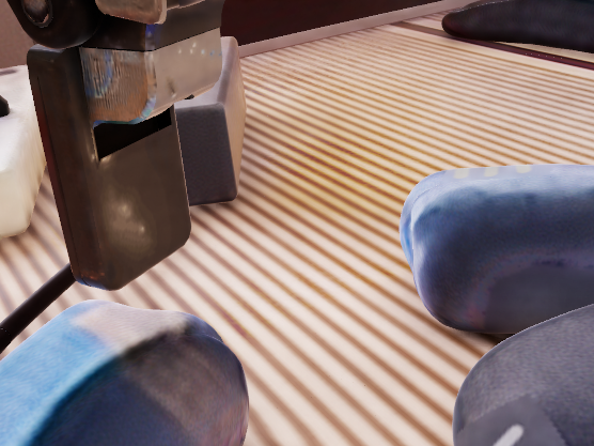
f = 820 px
**Question:** Compared with the black folded garment near <493, 21>, is point <357, 374> farther from the camera?
**Answer:** no

**Question:** Is the camera closer to point <207, 73> than to point <63, 390>?
**Answer:** yes

**Question:** How far off is point <213, 168> from whoever took this picture, in cm?
**Answer:** about 35.0 centimeters

**Question:** If you stretched a string from the black folded garment near <493, 21> straight to point <357, 374>, how long would it be, in cm?
**Answer:** about 38.7 centimeters

**Question:** Guess how far point <276, 65> is from the lens. (in cm)
**Answer:** about 57.7 centimeters

**Question:** Find the depth of point <32, 143>. (in cm)
**Answer:** about 40.0 centimeters

**Question:** Need depth of point <218, 71> from the camera. (in cm)
**Answer:** about 11.8 centimeters

